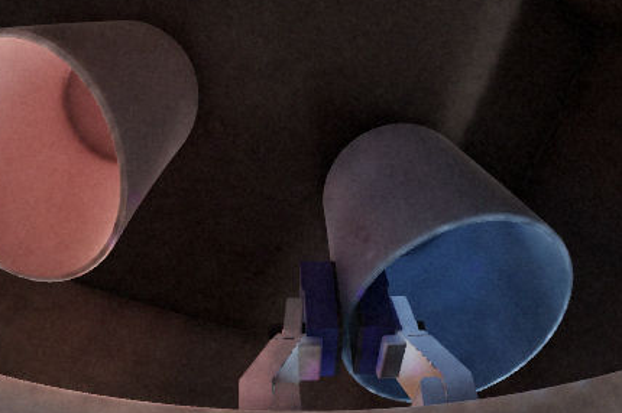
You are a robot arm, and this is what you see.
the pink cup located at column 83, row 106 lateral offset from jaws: 13 cm to the left
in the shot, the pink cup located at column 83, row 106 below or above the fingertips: above
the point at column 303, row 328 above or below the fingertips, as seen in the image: below
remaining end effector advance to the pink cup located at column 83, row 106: 7 cm
